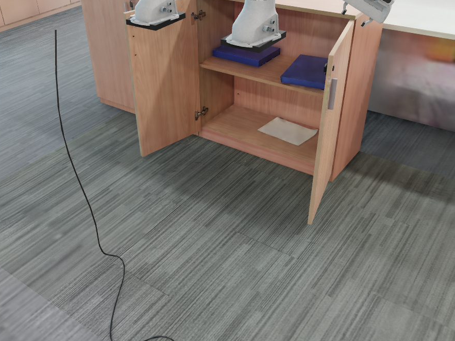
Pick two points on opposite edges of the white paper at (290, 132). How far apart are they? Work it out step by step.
True size ≈ 30.2 cm
Endpoints: (264, 124), (310, 138)
Apparent size = √((310 - 264)² + (138 - 124)²) = 48 px
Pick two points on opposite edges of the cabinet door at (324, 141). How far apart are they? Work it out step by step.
True size ≈ 84.4 cm
Endpoints: (312, 222), (340, 34)
Apparent size = √((340 - 312)² + (222 - 34)²) = 190 px
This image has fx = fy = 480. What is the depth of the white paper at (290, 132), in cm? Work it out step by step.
Distance = focal length · true size / apparent size = 480 · 30.2 / 48 = 302.0 cm
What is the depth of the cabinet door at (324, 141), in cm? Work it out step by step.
Distance = focal length · true size / apparent size = 480 · 84.4 / 190 = 213.2 cm
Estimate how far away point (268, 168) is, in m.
2.710
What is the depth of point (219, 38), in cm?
283.7
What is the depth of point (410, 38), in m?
2.798
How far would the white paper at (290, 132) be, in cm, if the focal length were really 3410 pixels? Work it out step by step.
Distance = focal length · true size / apparent size = 3410 · 30.2 / 48 = 2145.5 cm
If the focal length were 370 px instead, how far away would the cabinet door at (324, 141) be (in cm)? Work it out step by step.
Distance = focal length · true size / apparent size = 370 · 84.4 / 190 = 164.4 cm
